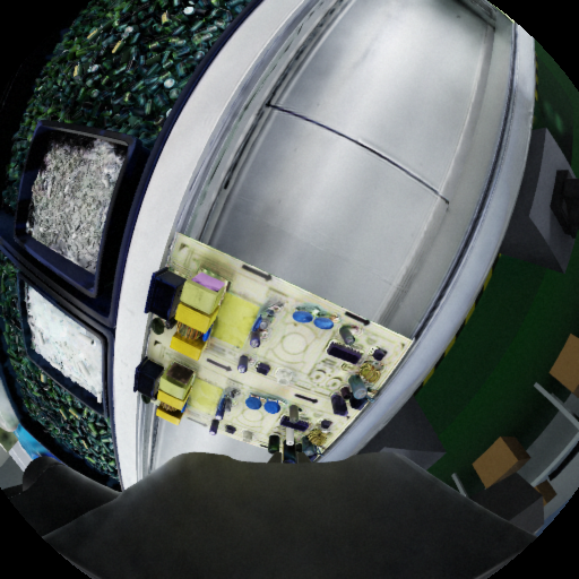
How far from the camera would you say the dark capacitor bin seen at column 98, row 309 is?
=> From where the picture was taken, the dark capacitor bin seen at column 98, row 309 is about 12.6 cm away.
How far from the camera would you say point column 354, row 106 is?
=> From where the picture was taken, point column 354, row 106 is about 13.9 cm away.
How far from the camera would you say the cream circuit board seen at column 297, row 360 is?
=> From where the picture was taken, the cream circuit board seen at column 297, row 360 is about 13.3 cm away.
